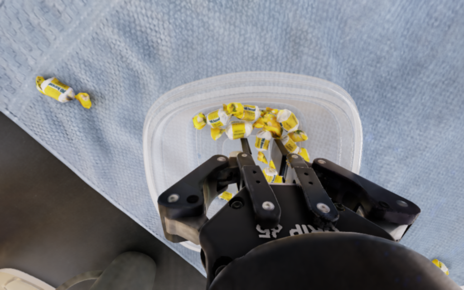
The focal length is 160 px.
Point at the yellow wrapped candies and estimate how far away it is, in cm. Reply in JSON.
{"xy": [294, 133], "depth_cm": 16.9}
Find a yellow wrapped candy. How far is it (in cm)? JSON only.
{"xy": [261, 143], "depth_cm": 16.7}
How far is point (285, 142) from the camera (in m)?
0.17
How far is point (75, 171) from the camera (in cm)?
20.1
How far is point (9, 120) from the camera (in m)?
0.18
